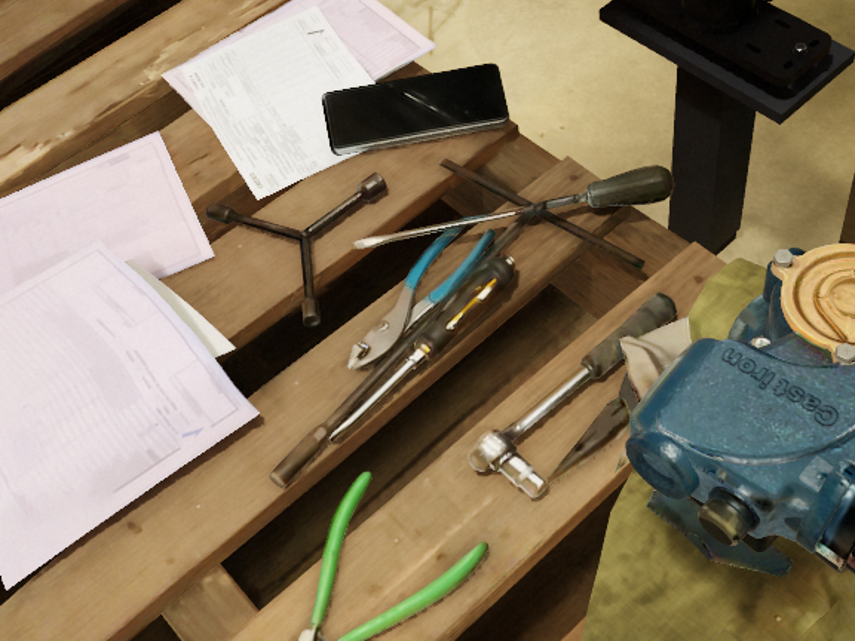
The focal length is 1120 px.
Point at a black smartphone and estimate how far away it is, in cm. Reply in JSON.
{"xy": [472, 89], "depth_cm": 101.6}
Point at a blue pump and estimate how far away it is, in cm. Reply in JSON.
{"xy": [757, 459], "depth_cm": 56.4}
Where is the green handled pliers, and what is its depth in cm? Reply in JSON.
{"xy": [480, 551], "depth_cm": 74.8}
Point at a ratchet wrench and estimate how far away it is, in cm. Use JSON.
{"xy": [652, 312], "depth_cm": 83.6}
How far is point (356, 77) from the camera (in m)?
1.052
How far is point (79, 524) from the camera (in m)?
0.785
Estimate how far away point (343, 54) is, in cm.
107.3
